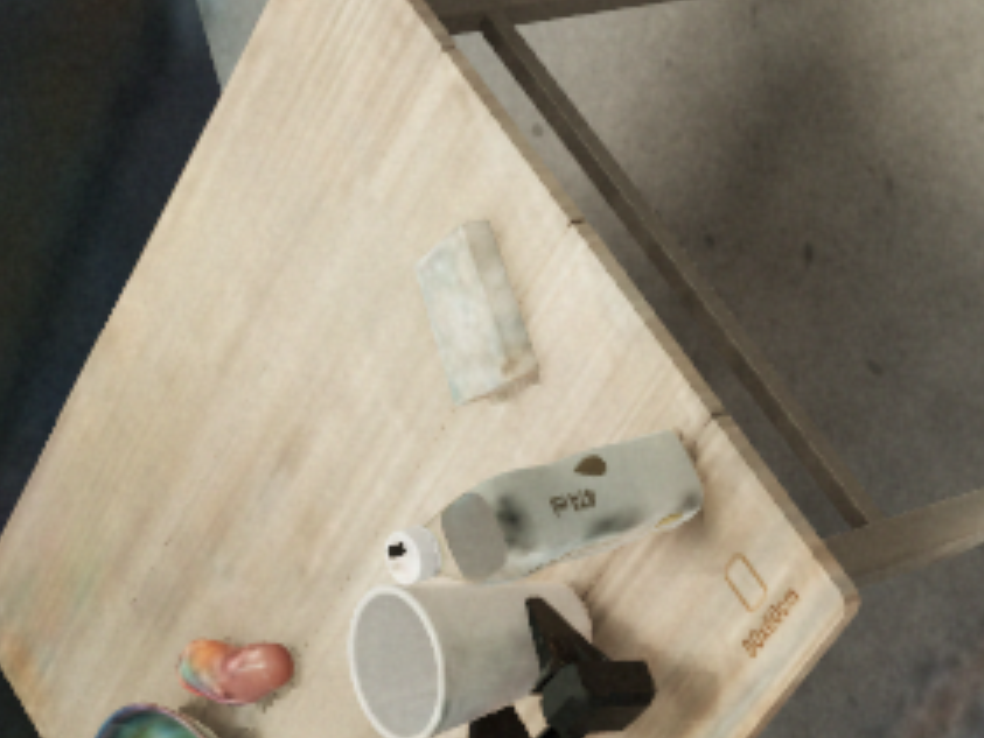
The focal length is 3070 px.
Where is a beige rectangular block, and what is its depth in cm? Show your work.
Position in the image: (499, 334)
Opposite edges: (446, 234), (498, 391)
Size in the image = sqrt((498 - 446)^2 + (391 - 234)^2) = 165 px
Actual size: about 10.4 cm
Distance = focal length * actual size / size in the image = 3070 * 10.4 / 165 = 193.5 cm
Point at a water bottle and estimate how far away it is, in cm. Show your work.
Position in the image: (663, 473)
Opposite edges: (548, 461), (579, 559)
Size in the image = sqrt((579 - 548)^2 + (559 - 461)^2) = 103 px
Actual size: about 6.1 cm
Distance = focal length * actual size / size in the image = 3070 * 6.1 / 103 = 181.8 cm
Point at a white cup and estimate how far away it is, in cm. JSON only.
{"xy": [393, 645], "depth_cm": 190.4}
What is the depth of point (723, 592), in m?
1.83
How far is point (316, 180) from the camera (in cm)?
205.9
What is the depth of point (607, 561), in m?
1.90
